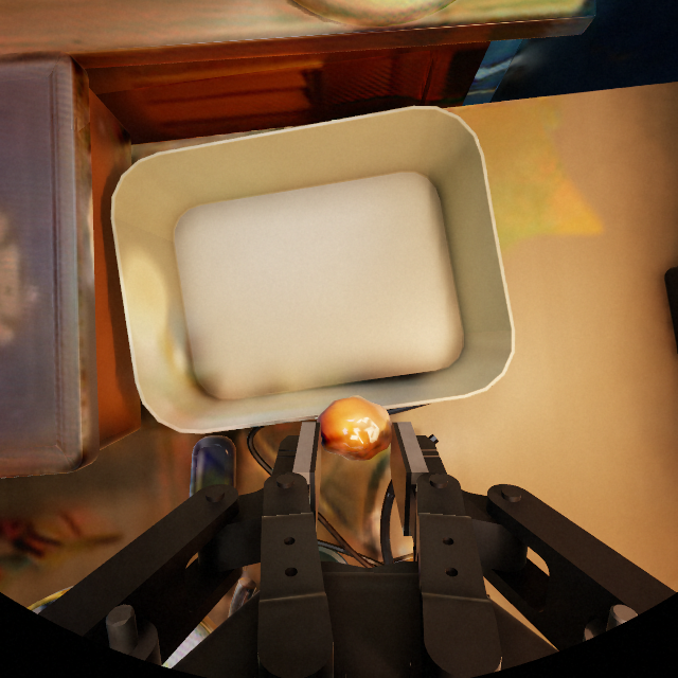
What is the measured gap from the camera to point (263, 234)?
263 mm

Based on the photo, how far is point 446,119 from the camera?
0.679 feet

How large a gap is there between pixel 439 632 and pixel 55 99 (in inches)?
9.34

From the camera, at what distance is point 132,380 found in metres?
0.26

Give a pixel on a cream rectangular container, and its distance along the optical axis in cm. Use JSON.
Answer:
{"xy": [311, 266], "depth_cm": 26.1}

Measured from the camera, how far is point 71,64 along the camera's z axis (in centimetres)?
20.2

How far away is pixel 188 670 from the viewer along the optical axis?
8.0cm

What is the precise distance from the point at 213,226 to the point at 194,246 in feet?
0.05

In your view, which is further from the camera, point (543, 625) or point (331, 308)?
point (331, 308)

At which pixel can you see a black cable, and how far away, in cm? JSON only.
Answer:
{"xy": [385, 542], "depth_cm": 23.8}

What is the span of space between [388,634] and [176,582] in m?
0.05

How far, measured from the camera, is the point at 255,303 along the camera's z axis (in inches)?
10.33

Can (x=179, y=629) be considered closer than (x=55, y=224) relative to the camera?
Yes

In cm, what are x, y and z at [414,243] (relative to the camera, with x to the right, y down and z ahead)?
(4.1, -5.2, 26.0)

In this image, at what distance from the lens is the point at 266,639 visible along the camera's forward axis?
0.08m

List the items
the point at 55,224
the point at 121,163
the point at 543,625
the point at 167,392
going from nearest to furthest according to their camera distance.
the point at 543,625, the point at 55,224, the point at 167,392, the point at 121,163

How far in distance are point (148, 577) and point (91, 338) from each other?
5.42 inches

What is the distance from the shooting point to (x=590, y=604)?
0.326ft

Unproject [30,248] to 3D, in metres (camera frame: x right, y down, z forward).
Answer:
(-0.130, -0.038, 0.200)
